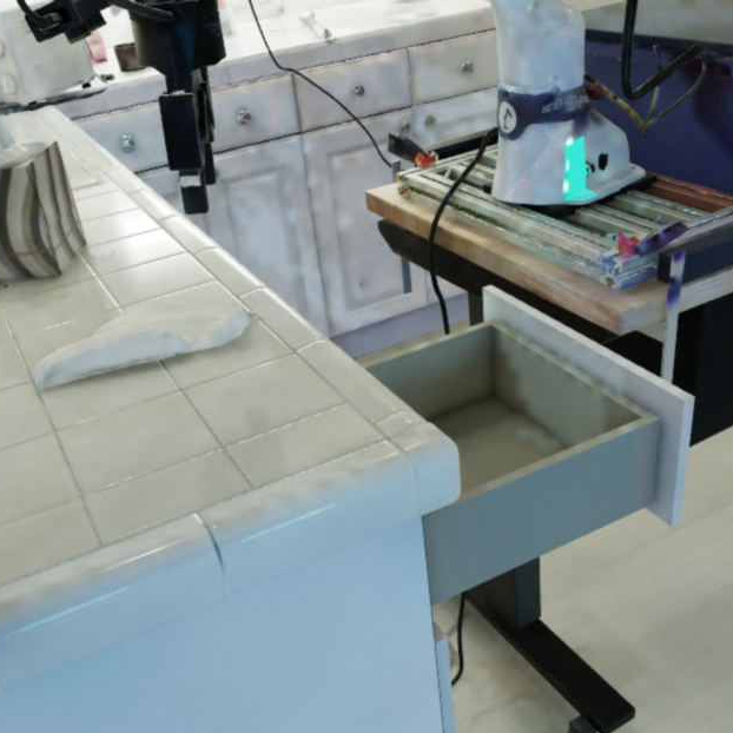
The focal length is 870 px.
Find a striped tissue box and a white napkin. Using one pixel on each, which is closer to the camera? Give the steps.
Striped tissue box: at (11, 224), depth ≈ 99.9 cm
White napkin: at (175, 325), depth ≈ 87.8 cm
Compare the depths: 87.8 < 99.9
Closer to the camera: white napkin
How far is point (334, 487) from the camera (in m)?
0.626
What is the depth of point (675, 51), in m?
1.216
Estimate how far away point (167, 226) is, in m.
1.147
